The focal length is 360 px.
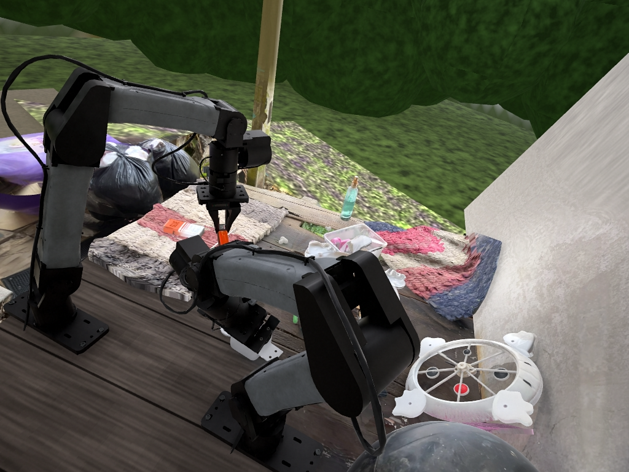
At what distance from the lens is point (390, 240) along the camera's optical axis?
1138 mm

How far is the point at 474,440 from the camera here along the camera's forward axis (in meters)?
0.439

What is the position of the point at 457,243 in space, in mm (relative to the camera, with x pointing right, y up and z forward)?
(478, -24, 1210)

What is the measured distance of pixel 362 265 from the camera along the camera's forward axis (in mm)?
345

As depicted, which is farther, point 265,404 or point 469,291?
point 469,291

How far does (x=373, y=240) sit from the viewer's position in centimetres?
102.4

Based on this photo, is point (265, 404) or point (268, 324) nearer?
point (265, 404)

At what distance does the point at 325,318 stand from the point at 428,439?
0.269 m

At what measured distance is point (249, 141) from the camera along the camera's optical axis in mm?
727

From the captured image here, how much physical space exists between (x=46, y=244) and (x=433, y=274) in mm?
906

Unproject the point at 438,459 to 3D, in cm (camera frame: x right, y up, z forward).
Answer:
(14.3, -25.7, 41.8)

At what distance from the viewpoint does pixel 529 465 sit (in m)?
0.432

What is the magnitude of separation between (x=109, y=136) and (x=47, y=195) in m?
0.701

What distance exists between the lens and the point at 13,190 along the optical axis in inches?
37.64

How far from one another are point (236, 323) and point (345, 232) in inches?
20.83

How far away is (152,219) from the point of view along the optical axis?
99.7 centimetres

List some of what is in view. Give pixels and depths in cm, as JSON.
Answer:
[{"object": "white fan blade", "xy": [353, 247], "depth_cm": 96.0}, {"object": "striped rag mat", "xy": [461, 276], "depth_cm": 104.6}, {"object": "clear bottle", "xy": [346, 217], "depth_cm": 119.6}]

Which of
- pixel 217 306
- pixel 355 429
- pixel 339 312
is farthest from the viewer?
pixel 217 306
